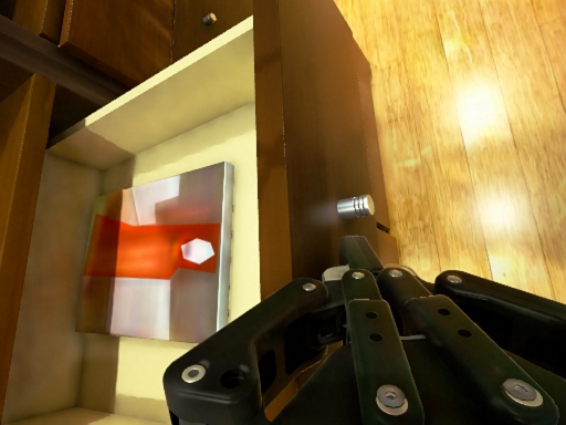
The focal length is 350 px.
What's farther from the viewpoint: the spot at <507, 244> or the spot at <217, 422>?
the spot at <507, 244>

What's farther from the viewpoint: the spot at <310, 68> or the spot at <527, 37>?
the spot at <527, 37>

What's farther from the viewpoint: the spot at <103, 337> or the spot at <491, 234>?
the spot at <491, 234>

